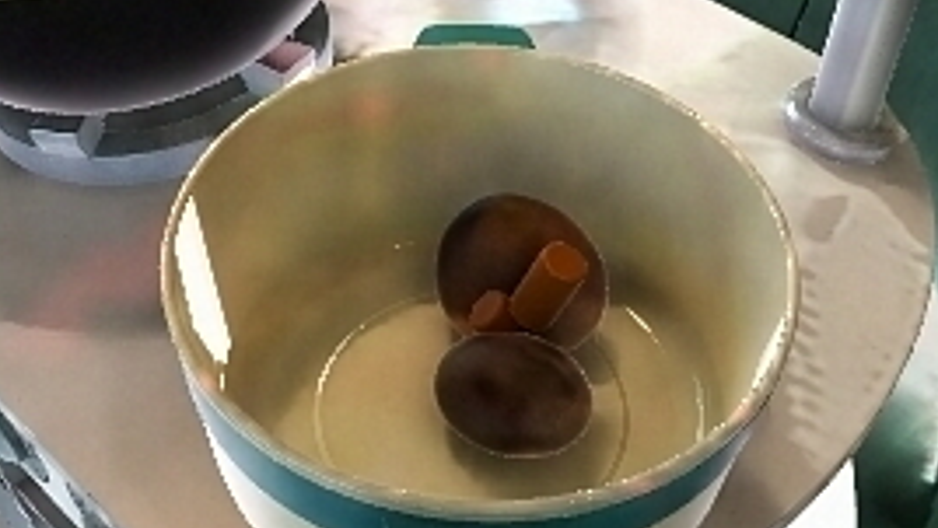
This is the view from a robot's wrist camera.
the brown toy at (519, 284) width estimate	3.3 centimeters.
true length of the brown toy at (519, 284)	5.9 centimeters.
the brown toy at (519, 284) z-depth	24.9 centimeters.
